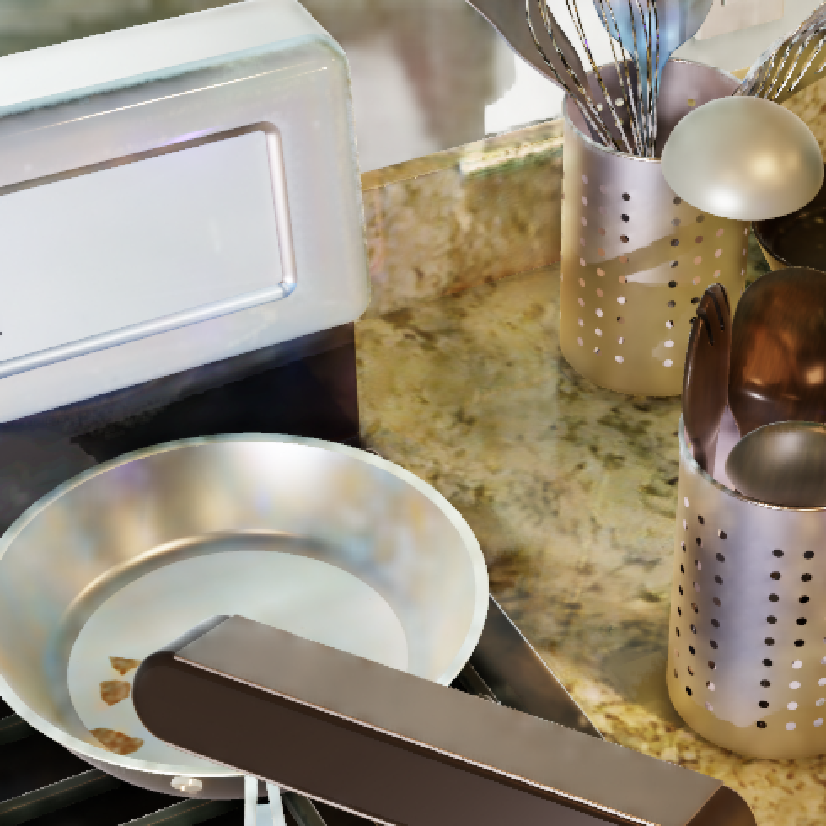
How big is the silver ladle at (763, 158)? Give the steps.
Real size ≈ 9.0 cm
Edge pixels: (660, 158), (822, 158)
Size in pixels = 822 - 660 = 162 px
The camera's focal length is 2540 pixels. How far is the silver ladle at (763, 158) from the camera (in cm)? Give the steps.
Depth = focal length × real size / size in pixels = 2540 × 9.0 / 162 = 141.1 cm
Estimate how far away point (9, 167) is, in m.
1.303
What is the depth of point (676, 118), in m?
1.609
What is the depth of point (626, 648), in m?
1.429
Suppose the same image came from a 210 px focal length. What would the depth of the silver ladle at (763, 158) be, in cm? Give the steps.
Depth = focal length × real size / size in pixels = 210 × 9.0 / 162 = 11.7 cm
